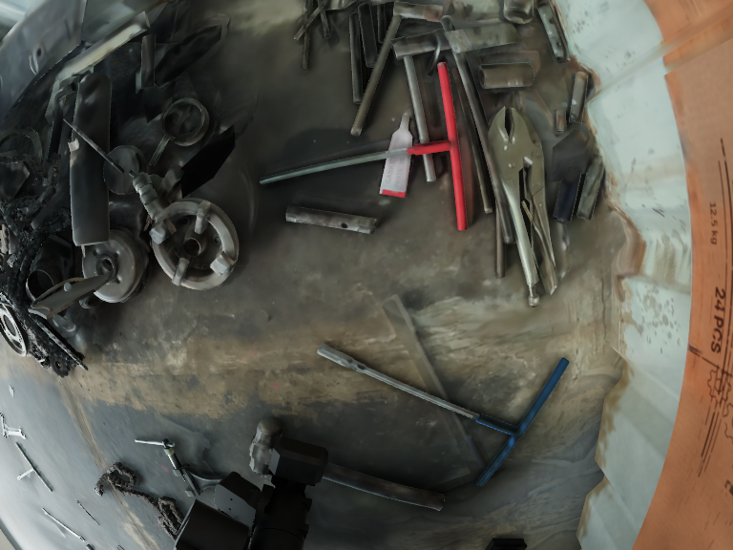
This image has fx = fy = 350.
The vector from the round metal ring at pixel (x=185, y=127) to the surface at (x=222, y=213) has a length of 13.8cm.
The real-world distance between the locking pliers at pixel (x=519, y=147) and the surface at (x=209, y=28) is approximately 43.5cm.
From the viewpoint of this photo, the round metal ring at pixel (x=185, y=127) is 38.5cm away.
Between the thin brown bar at pixel (x=461, y=91) and the surface at (x=132, y=472), the lens is nearest to the thin brown bar at pixel (x=461, y=91).
